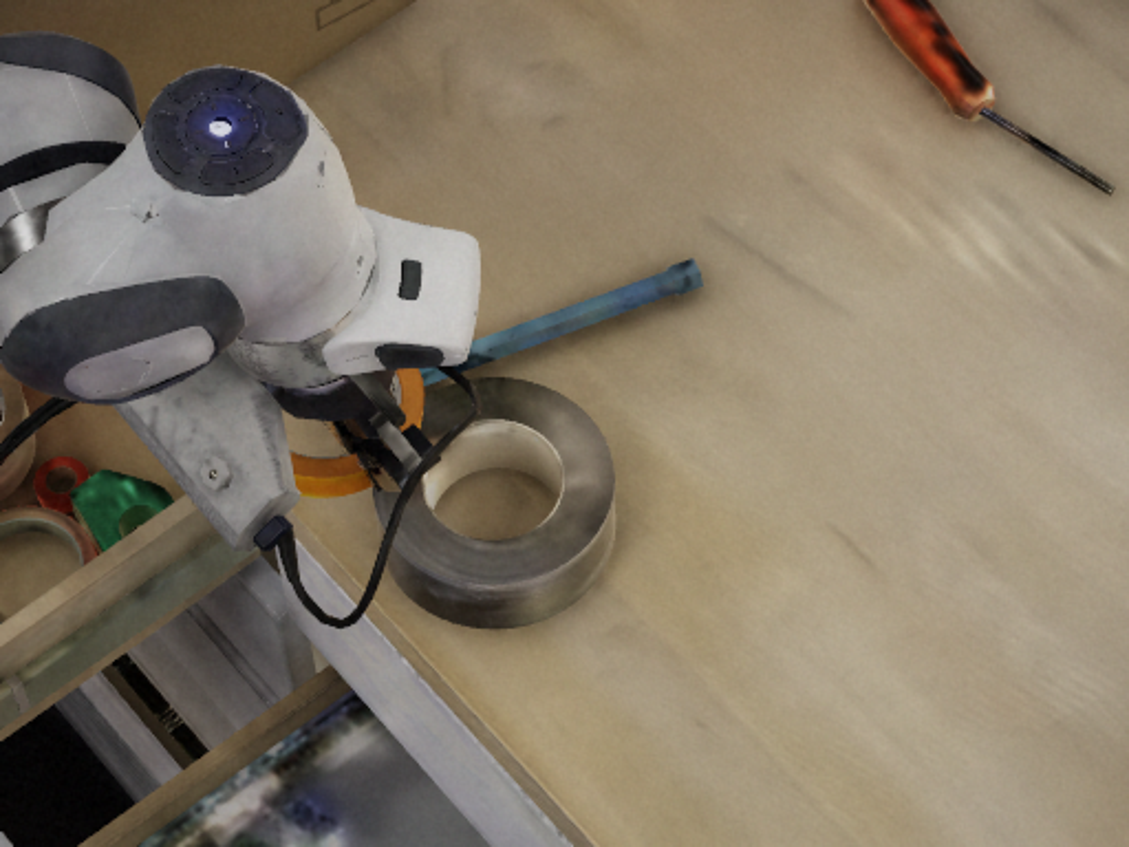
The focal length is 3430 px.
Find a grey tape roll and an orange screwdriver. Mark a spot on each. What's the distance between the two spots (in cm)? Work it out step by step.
Grey tape roll: pixel (426, 552), depth ≈ 183.8 cm
Orange screwdriver: pixel (920, 29), depth ≈ 203.7 cm
Offset in the image plane ≈ 41.6 cm
Depth offset = 203.7 - 183.8 = 19.9 cm
Distance = √(offset in the image plane² + depth offset²) = √(41.6² + 19.9²) = 46.1 cm
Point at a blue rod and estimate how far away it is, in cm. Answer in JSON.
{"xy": [512, 338], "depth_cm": 194.4}
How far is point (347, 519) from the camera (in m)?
1.908
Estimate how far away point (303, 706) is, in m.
2.089
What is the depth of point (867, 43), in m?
2.063
